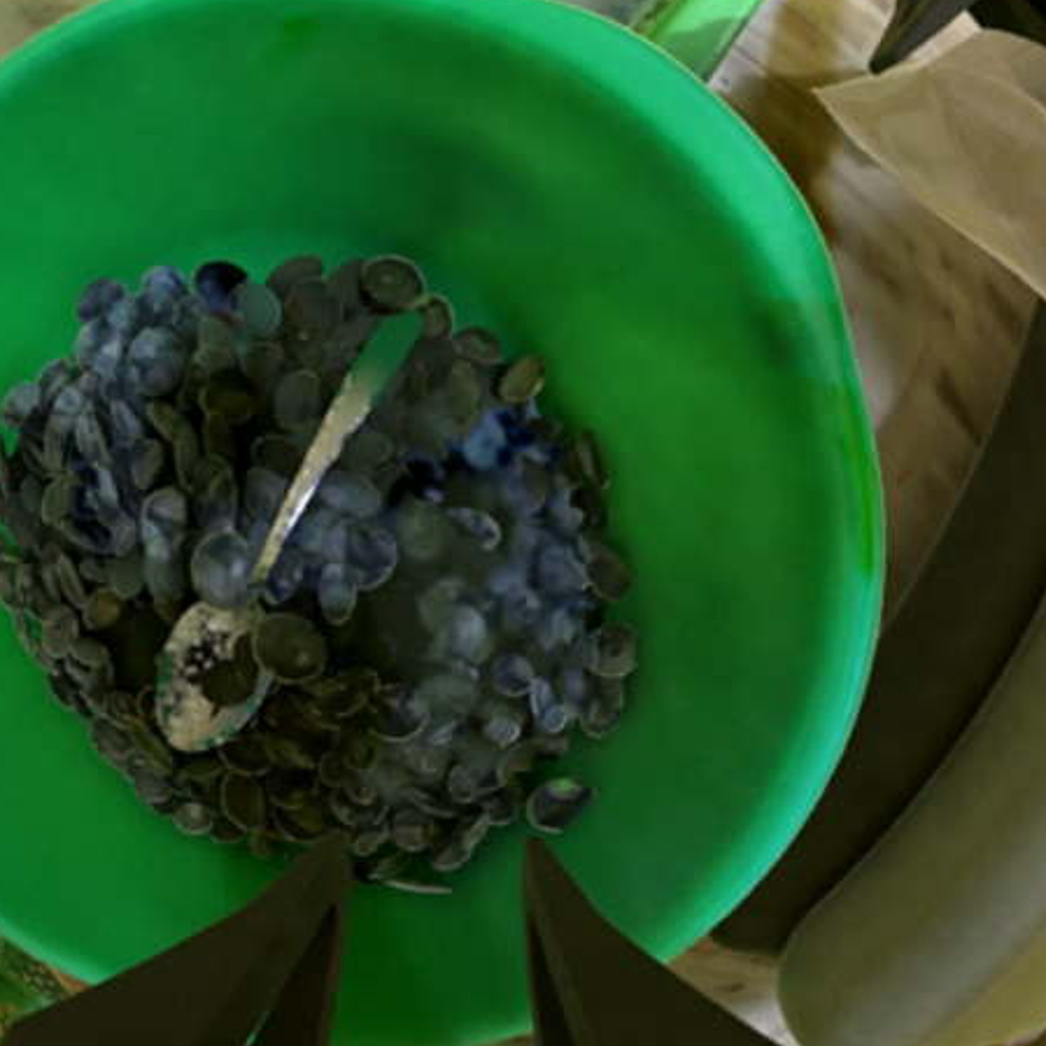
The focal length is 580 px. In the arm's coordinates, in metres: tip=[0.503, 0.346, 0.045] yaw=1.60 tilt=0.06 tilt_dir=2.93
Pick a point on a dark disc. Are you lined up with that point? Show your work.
Dark disc: at (387, 704)
Going straight down, the gripper lands at: (447, 649)
Gap right in the picture ~ -0.022 m
Gap up in the picture ~ -0.018 m
Picture right, in the arm's axes = (cos(yaw), sin(yaw)) = (cos(1.60), sin(1.60)) = (-0.029, 1.000)
Picture up, in the arm's axes = (-sin(yaw), cos(yaw)) = (-1.000, -0.029)
Move = gap right * picture right + gap up * picture up = -0.022 * (-0.029, 1.000) + (-0.018) * (-1.000, -0.029) = (0.019, -0.021) m
New position = tip + move = (0.503, 0.346) + (0.019, -0.021) = (0.522, 0.325) m
Length of the move = sqrt(0.019**2 + (-0.021)**2) = 0.028 m
Lined up (within 0.02 m)? 0.028 >= 0.02, so no
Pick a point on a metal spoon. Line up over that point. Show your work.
Metal spoon: at (180, 725)
Going straight down, the gripper lands at: (447, 649)
Gap right in the picture ~ -0.092 m
Gap up in the picture ~ -0.020 m
Picture right, in the arm's axes = (cos(yaw), sin(yaw)) = (cos(1.60), sin(1.60)) = (-0.029, 1.000)
Picture up, in the arm's axes = (-sin(yaw), cos(yaw)) = (-1.000, -0.029)
Move = gap right * picture right + gap up * picture up = -0.092 * (-0.029, 1.000) + (-0.020) * (-1.000, -0.029) = (0.023, -0.091) m
New position = tip + move = (0.503, 0.346) + (0.023, -0.091) = (0.526, 0.255) m
Length of the move = sqrt(0.023**2 + (-0.091)**2) = 0.094 m
Lined up to begin with (within 0.02 m)? 0.094 >= 0.02, so no
